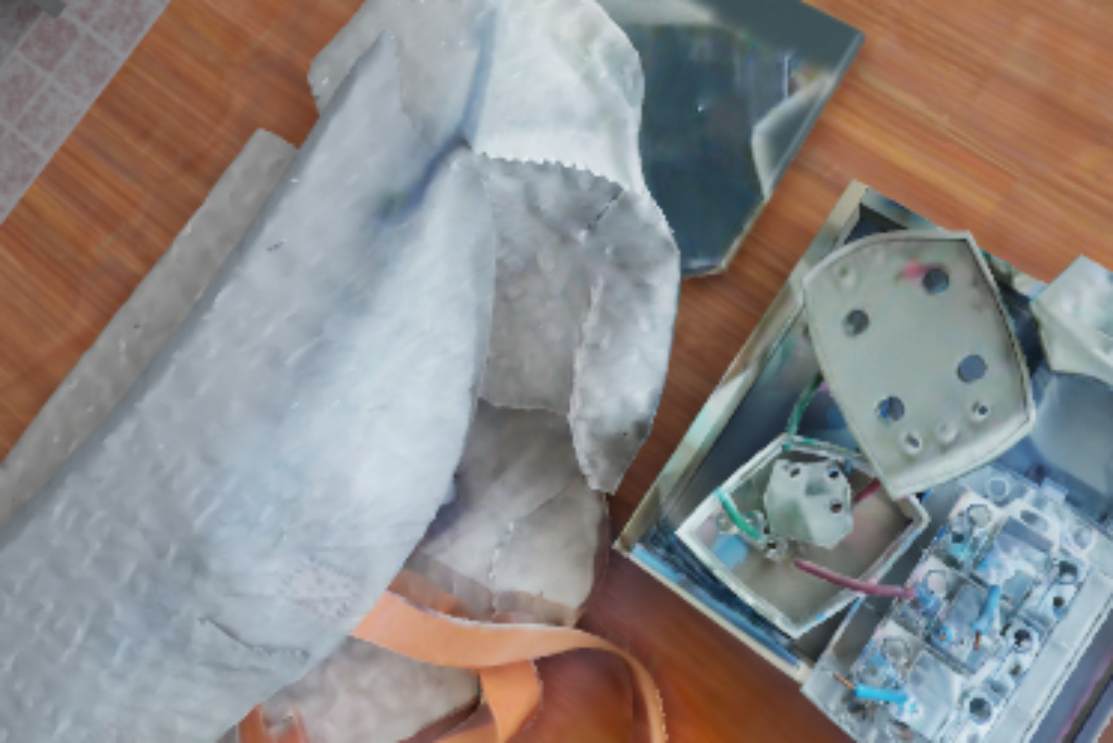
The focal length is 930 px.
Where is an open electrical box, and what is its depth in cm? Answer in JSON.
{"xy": [771, 511], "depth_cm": 31.0}
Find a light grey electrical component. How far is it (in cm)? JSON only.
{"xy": [1033, 616], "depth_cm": 28.7}
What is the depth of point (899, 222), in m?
0.340
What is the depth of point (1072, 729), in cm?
30.1
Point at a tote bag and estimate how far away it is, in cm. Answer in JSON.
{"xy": [398, 347], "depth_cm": 33.4}
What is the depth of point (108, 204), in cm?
48.0
